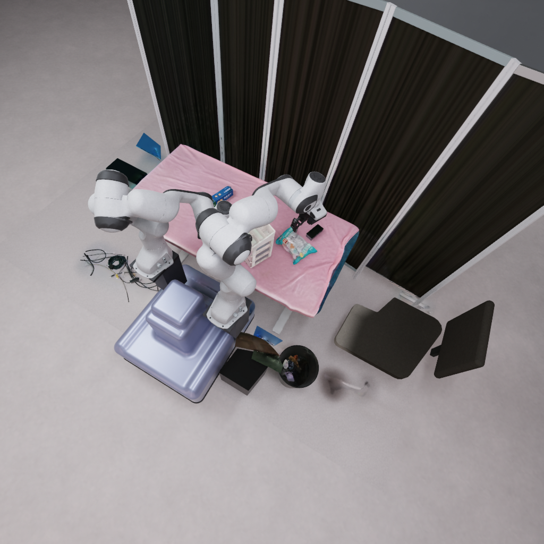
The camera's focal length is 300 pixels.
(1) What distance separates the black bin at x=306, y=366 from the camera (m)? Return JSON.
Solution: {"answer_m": 2.05}
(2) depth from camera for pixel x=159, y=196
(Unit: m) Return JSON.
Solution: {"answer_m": 1.09}
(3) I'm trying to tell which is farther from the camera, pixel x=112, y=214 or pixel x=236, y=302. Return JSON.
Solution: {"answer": "pixel x=236, y=302"}
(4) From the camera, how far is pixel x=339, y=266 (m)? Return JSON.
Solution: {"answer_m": 1.79}
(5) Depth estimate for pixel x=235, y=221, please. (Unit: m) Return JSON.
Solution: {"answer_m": 0.96}
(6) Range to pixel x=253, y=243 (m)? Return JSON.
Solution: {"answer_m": 1.57}
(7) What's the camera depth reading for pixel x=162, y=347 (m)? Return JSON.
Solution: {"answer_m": 1.82}
